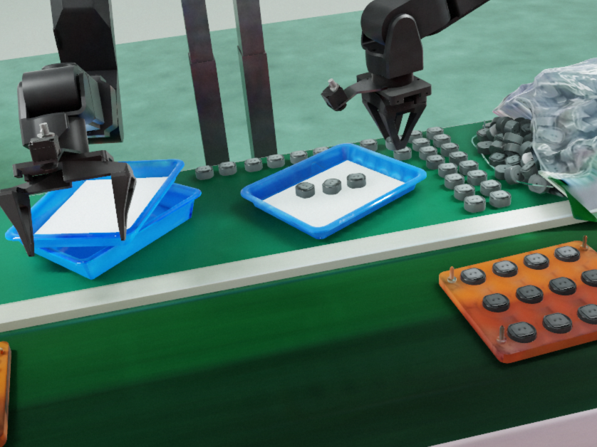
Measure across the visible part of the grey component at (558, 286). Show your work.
True size ≈ 2.9 cm
Opposite edges: (548, 286), (576, 286)
Apparent size = 576 - 548 = 28 px
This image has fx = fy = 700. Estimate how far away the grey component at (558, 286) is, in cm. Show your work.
Distance = focal length * true size / apparent size = 700 * 2.9 / 28 = 72.5 cm
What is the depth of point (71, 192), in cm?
100.9
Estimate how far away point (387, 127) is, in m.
0.97
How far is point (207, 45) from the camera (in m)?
1.25
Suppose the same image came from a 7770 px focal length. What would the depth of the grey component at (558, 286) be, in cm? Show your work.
Distance = focal length * true size / apparent size = 7770 * 2.9 / 28 = 804.8 cm
